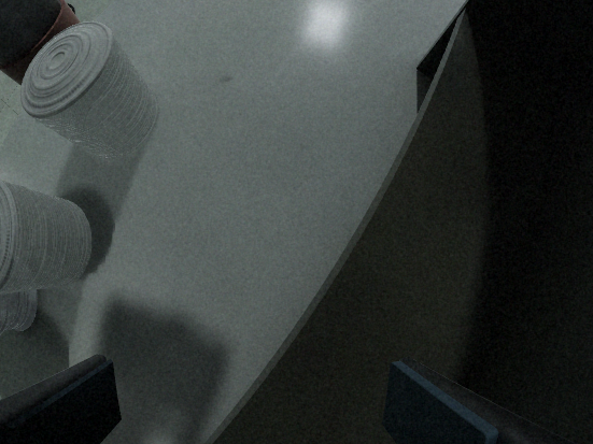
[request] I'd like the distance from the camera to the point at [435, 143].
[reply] 15.3 centimetres
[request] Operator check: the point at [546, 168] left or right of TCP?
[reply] Right
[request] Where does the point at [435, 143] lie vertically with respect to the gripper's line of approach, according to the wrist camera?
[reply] Up: 10.9 centimetres
